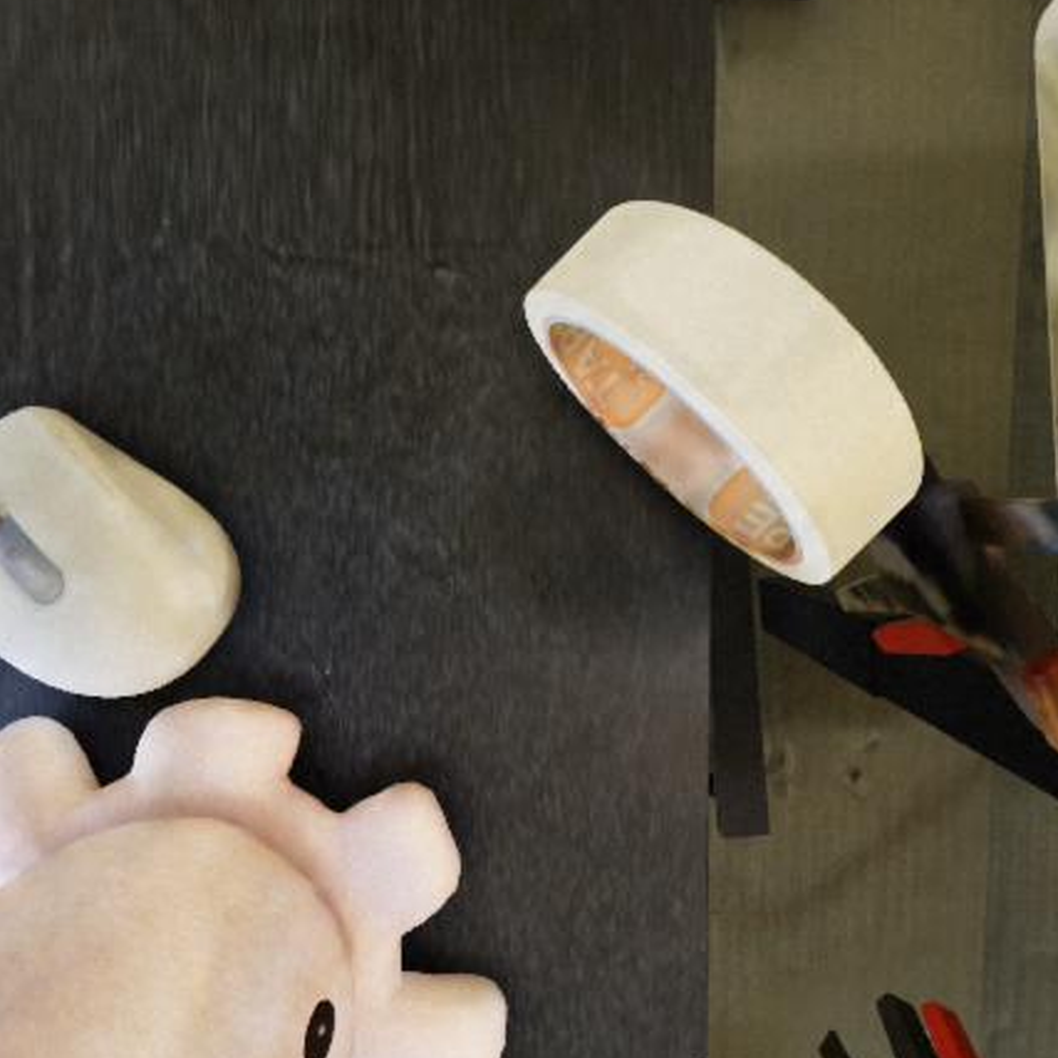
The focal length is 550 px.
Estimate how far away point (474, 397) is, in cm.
17.7
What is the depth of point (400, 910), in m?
0.161
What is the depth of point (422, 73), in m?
0.174
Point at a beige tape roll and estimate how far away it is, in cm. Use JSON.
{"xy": [801, 415], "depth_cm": 8.6}
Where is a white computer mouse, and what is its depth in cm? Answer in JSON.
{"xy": [85, 583], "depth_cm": 14.5}
